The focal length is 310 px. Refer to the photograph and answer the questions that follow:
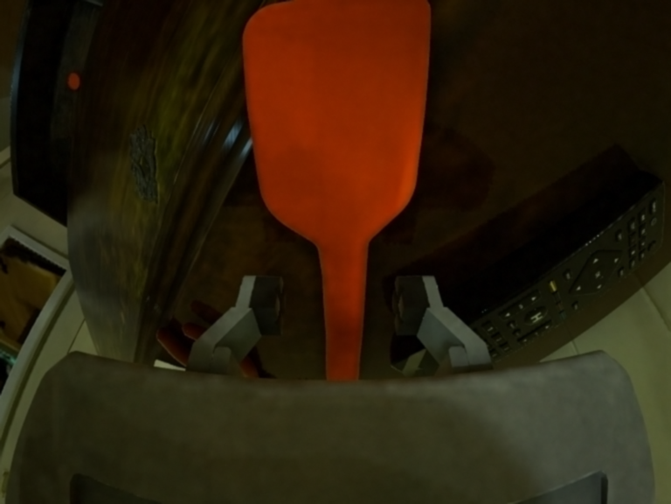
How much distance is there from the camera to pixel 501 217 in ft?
0.396

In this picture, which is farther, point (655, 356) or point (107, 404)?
point (655, 356)

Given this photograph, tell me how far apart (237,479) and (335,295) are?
9.2 cm

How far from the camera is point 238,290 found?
15.3cm

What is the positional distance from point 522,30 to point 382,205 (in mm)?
79

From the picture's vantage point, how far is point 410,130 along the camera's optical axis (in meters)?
0.089

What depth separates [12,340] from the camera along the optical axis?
53.8 centimetres

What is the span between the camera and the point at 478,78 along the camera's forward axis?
0.275 feet

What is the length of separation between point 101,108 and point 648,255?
1.256 feet

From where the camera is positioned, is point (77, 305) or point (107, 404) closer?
point (107, 404)

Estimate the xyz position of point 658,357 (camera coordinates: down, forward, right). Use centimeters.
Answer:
(8.0, 13.8, 24.5)

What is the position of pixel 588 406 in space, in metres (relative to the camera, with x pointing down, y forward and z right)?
(0.045, 0.063, 0.074)

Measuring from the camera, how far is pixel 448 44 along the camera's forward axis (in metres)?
0.077

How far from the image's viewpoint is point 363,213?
4.28 inches

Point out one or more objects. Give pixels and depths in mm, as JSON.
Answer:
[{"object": "orange spatula", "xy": [348, 157], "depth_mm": 95}, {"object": "black remote control", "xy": [533, 277], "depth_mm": 114}]

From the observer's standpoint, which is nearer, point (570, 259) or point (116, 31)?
point (570, 259)

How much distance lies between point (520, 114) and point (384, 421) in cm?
10.6

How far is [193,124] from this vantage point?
0.100 metres
